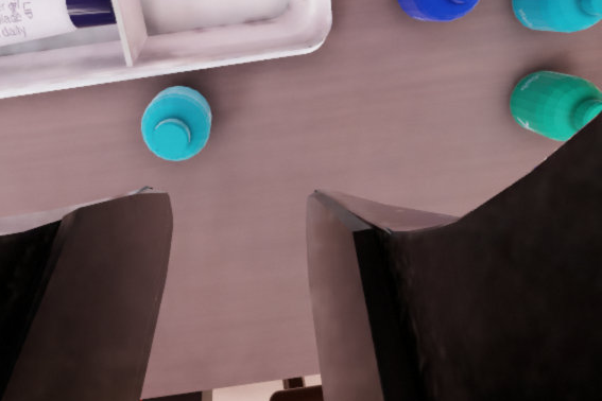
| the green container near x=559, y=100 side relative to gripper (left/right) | Right. |
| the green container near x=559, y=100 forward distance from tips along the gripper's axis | 8.1 centimetres. |
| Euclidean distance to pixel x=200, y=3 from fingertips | 11.3 centimetres. |
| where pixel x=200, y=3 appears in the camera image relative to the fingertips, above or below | Above. |
